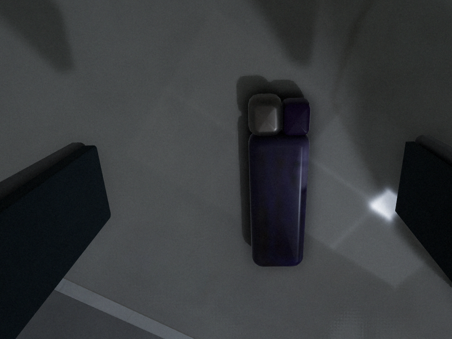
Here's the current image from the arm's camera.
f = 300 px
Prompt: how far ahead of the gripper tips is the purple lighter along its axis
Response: ~1.3 inches

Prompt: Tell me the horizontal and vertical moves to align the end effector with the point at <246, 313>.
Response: 0.1 inches to the left; 4.2 inches down

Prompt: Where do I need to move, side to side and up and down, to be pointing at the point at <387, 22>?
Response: 1.9 inches to the right; 1.6 inches up

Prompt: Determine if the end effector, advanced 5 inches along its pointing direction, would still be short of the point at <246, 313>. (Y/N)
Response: N

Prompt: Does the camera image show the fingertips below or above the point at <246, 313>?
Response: above

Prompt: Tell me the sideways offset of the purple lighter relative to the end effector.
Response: 0.4 inches to the right

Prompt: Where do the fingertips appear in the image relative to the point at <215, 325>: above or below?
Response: above

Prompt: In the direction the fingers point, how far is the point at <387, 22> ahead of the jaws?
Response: ~1.6 inches

